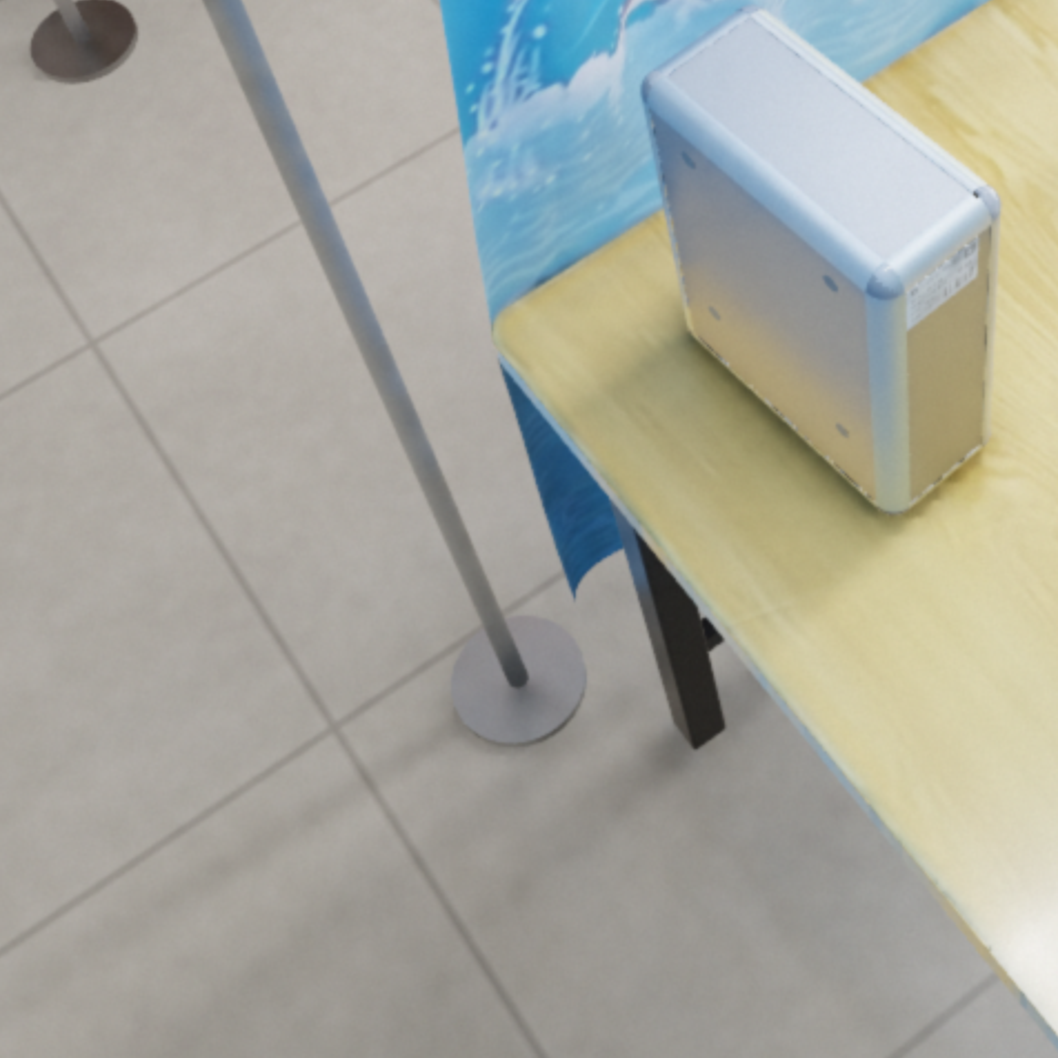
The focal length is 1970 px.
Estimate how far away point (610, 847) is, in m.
1.935
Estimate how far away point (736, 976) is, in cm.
185.4
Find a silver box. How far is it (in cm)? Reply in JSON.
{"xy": [896, 254], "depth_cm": 106.8}
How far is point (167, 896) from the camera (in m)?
1.940
